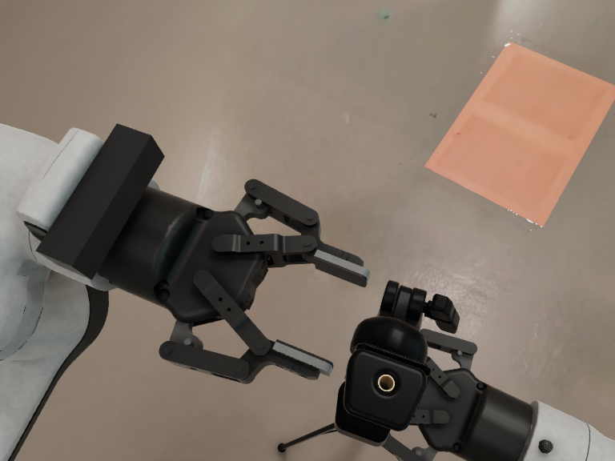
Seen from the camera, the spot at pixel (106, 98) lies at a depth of 151 centimeters.
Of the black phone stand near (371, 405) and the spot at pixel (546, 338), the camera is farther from the spot at pixel (546, 338).
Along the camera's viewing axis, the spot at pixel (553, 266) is 122 centimeters out.
